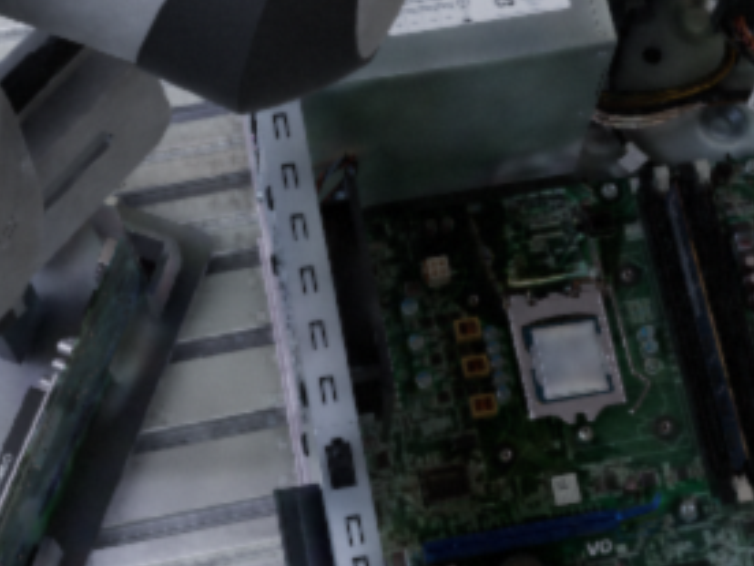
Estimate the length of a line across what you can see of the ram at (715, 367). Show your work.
Actual span ≈ 13.5 cm
Edge pixels: (669, 189), (742, 467)
Span in pixels = sqrt((742 - 669)^2 + (467 - 189)^2) = 287 px
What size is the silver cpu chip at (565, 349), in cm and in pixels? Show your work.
Actual span ≈ 3.6 cm
Edge pixels: (560, 322), (576, 398)
Span in pixels = sqrt((576 - 560)^2 + (398 - 322)^2) = 78 px
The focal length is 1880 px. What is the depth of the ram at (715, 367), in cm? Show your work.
Depth = focal length * actual span / span in pixels = 1880 * 13.5 / 287 = 88.4 cm
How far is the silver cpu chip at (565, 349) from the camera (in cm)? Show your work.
Depth = focal length * actual span / span in pixels = 1880 * 3.6 / 78 = 86.8 cm
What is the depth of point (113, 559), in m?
0.86
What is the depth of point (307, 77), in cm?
48.6
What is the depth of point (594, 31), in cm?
78.9
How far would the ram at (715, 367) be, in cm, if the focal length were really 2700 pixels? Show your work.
Depth = focal length * actual span / span in pixels = 2700 * 13.5 / 287 = 127.0 cm
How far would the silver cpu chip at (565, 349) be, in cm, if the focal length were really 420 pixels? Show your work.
Depth = focal length * actual span / span in pixels = 420 * 3.6 / 78 = 19.4 cm
